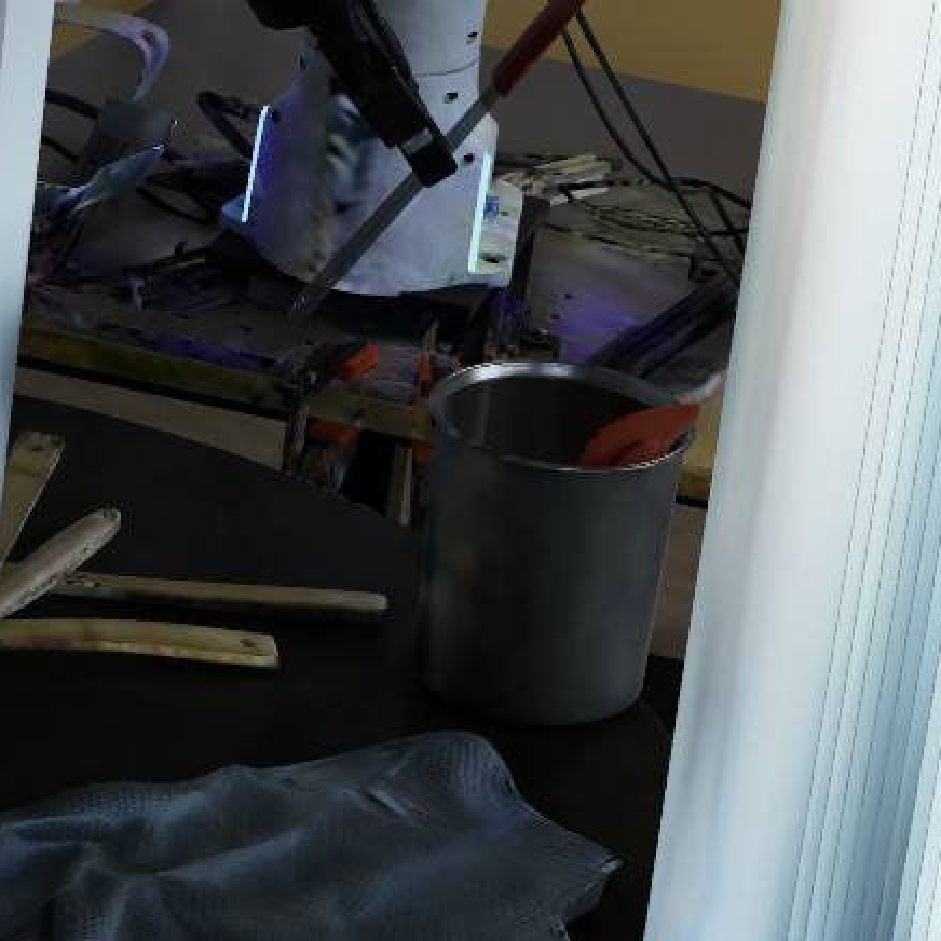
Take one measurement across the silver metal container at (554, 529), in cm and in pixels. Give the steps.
Real size ≈ 20.8 cm
Endpoints: (543, 724), (565, 360)
Size in the image = sqrt((565 - 543)^2 + (724 - 360)^2) = 365 px
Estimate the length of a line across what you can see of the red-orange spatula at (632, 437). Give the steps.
Real size ≈ 6.1 cm
Endpoints: (584, 450), (692, 423)
Size in the image = sqrt((692 - 584)^2 + (450 - 423)^2) = 111 px
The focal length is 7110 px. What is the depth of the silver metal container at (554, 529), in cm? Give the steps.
Depth = focal length * real size / size in the image = 7110 * 20.8 / 365 = 405.2 cm
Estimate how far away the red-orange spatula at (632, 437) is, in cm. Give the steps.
Depth = focal length * real size / size in the image = 7110 * 6.1 / 111 = 390.7 cm
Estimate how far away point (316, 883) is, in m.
3.636
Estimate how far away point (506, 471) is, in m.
3.809
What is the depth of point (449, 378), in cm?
388.4
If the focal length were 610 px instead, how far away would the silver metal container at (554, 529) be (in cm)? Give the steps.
Depth = focal length * real size / size in the image = 610 * 20.8 / 365 = 34.8 cm
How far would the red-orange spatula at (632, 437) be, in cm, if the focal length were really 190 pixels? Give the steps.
Depth = focal length * real size / size in the image = 190 * 6.1 / 111 = 10.4 cm
